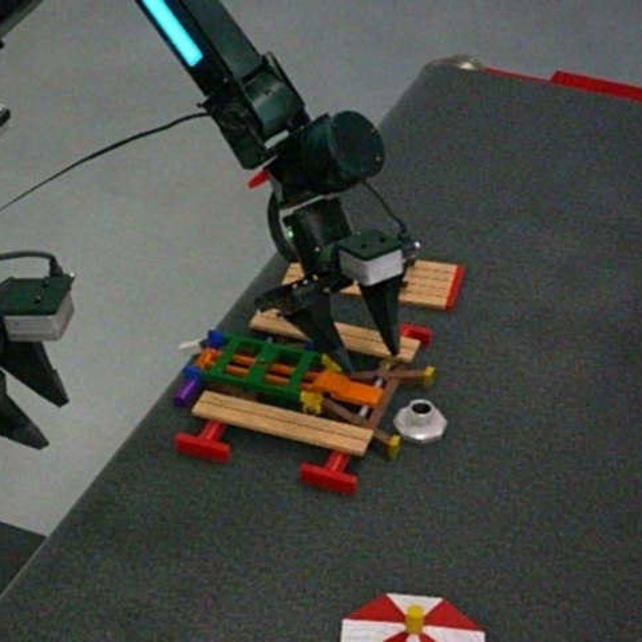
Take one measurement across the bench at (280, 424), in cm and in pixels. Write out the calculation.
Actual size ≈ 16.5 cm
Endpoints: (195, 405), (367, 445)
Size in pixels = √((367 - 195)² + (445 - 405)²) = 177 px
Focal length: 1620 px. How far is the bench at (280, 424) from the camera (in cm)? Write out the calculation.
Distance from the camera = focal length · actual size / size in pixels = 1620 · 16.5 / 177 = 151.0 cm
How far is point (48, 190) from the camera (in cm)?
332.7
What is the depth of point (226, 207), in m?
3.263
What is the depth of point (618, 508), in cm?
140.3
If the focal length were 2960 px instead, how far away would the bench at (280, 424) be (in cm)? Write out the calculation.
Distance from the camera = focal length · actual size / size in pixels = 2960 · 16.5 / 177 = 275.9 cm
